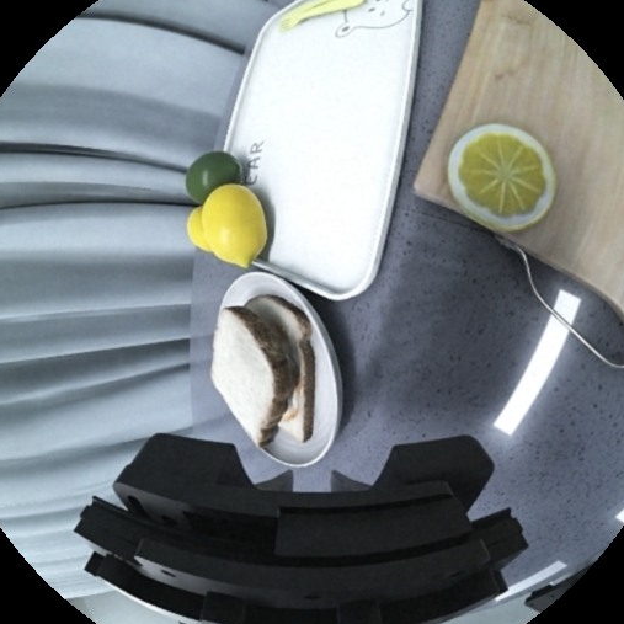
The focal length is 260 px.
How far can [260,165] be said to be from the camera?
252 mm

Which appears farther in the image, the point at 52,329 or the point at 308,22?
the point at 52,329

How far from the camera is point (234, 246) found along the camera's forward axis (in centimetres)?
21.7

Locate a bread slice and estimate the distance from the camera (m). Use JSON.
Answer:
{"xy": [252, 376], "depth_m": 0.211}

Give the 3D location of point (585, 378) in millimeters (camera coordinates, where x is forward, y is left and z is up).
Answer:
(80, -146, -35)

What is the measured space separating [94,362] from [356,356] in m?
0.50

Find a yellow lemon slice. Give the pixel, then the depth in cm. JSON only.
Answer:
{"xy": [484, 177], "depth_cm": 9.6}

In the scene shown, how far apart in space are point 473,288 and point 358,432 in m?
0.14

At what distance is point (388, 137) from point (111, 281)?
0.45 m

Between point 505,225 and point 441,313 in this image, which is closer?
point 505,225

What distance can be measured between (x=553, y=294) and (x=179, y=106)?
1.771 ft

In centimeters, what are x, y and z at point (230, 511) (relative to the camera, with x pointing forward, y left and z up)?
(2.9, 1.2, -2.9)

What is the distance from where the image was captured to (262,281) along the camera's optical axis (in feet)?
0.79

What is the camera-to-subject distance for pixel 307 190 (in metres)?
0.21

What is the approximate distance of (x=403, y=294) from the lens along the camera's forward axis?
0.531 feet

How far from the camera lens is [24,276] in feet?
0.75

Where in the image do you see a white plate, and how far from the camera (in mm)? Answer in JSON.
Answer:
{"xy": [294, 454], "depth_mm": 236}

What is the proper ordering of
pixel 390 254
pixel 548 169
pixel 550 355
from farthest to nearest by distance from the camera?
1. pixel 390 254
2. pixel 550 355
3. pixel 548 169

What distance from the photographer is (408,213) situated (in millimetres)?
152

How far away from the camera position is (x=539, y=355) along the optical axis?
0.10m
